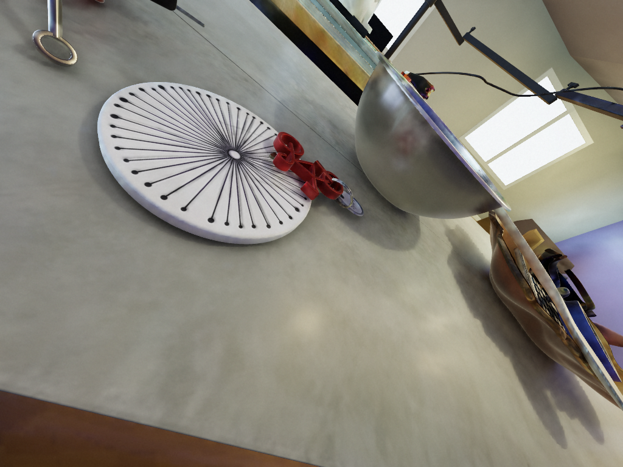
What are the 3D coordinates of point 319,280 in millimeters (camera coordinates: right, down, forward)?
(4, 26, 112)

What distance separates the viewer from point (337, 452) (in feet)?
0.25

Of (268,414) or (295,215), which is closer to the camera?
(268,414)

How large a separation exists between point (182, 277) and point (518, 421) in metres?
0.26

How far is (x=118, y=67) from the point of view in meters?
0.11

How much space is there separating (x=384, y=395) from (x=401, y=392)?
0.044ft

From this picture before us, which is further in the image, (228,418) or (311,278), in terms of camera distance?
(311,278)

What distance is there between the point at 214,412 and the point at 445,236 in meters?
0.32

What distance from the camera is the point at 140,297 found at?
6.5 cm

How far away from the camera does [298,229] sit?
123 mm

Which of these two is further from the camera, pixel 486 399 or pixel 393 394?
pixel 486 399

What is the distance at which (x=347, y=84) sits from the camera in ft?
1.70

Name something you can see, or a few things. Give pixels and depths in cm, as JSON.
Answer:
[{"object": "red bicycle key fob", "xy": [311, 189], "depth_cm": 12.3}, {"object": "white coaster", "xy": [186, 133], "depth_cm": 9.8}, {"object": "wooden bowl", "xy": [557, 345], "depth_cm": 21.9}, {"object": "wooden spoon", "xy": [593, 360], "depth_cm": 18.0}, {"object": "steel mixing bowl", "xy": [406, 134], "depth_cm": 15.1}]

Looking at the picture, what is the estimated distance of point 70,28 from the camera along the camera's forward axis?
0.10m

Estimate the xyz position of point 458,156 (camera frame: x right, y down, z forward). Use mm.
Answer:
(97, -51, 134)

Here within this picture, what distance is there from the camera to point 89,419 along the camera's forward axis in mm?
191

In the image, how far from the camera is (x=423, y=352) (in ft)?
0.44
